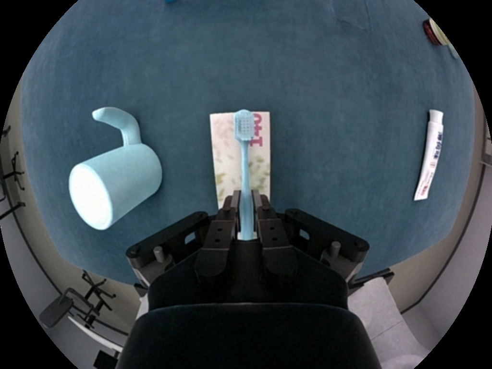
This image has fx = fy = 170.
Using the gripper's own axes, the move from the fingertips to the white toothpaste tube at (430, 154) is 33.7 cm to the right, 5.9 cm up and 4.7 cm forward.
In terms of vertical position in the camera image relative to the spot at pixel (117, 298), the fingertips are further up.
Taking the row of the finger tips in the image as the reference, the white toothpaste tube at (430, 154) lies above it.
